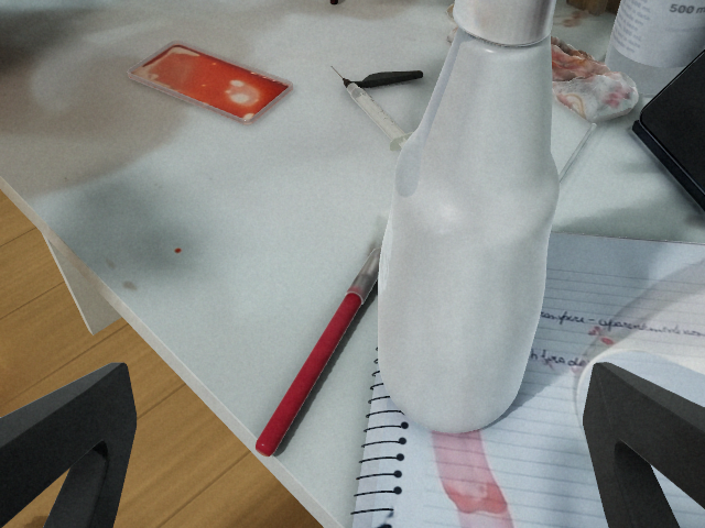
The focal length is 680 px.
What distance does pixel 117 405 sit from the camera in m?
0.117

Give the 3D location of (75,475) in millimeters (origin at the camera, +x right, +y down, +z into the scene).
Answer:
(-45, 35, 111)

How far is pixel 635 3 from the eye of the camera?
49.3 centimetres

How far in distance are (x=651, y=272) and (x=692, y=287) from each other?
0.075 ft

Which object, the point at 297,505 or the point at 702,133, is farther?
the point at 297,505

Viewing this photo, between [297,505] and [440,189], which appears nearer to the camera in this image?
[440,189]

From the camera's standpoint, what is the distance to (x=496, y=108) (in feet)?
0.737

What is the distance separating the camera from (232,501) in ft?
3.657

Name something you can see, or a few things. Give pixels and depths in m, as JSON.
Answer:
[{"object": "red cylinder", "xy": [324, 342], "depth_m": 0.363}, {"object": "red tray", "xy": [246, 97], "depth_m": 0.527}, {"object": "clear syringe", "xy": [351, 88], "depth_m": 0.523}, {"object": "white spray bottle", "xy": [484, 310], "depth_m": 0.266}, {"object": "stained paper towels", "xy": [586, 79], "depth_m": 0.514}]

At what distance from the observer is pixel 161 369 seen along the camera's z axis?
1284 mm

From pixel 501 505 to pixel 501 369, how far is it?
62 millimetres

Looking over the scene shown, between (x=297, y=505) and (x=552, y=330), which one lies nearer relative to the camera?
(x=552, y=330)

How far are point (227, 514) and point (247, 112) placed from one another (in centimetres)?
79.2

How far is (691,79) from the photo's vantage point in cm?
46.8

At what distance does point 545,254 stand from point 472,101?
0.267 ft

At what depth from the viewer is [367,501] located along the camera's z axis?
0.997 feet

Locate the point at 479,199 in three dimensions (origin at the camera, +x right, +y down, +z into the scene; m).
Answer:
(0.045, -0.023, 0.243)

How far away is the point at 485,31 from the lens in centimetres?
21.3
